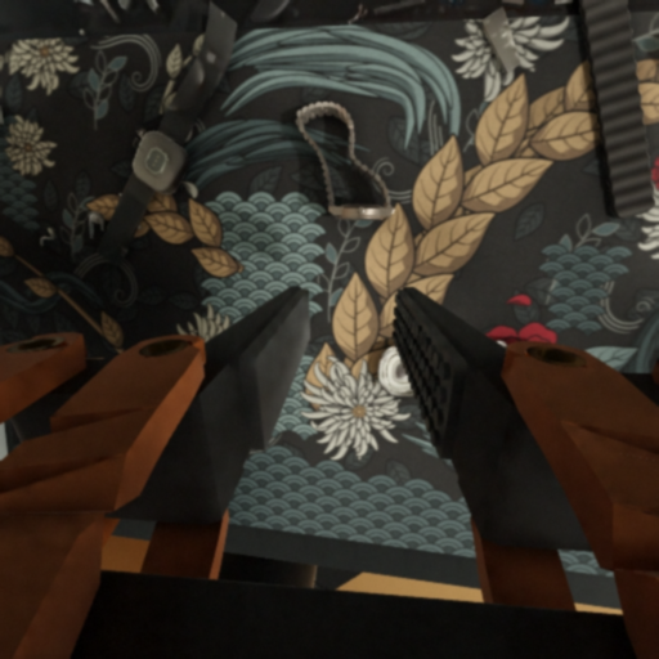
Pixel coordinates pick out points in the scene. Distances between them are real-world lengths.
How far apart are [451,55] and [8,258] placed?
1.107ft

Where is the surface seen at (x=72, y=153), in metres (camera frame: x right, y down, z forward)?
(-0.181, -0.124, 0.198)

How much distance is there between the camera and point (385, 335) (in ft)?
0.628

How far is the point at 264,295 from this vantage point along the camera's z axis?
197mm

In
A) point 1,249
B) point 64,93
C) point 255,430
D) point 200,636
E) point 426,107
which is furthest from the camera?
point 1,249

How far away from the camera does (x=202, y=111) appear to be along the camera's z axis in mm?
184

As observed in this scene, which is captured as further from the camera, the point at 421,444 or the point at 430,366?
the point at 421,444

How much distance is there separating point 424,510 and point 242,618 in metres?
0.235

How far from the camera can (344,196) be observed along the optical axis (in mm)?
182

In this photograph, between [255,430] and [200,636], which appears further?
[255,430]

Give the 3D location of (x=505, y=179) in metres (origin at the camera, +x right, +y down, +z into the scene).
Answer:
(0.107, -0.091, 0.171)

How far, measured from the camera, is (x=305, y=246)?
7.45 inches

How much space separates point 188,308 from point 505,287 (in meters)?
0.216

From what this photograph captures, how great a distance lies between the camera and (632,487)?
0.017 meters

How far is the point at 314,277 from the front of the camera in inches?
7.53

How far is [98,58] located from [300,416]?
0.278 metres

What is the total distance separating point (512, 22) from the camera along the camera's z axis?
0.159 m
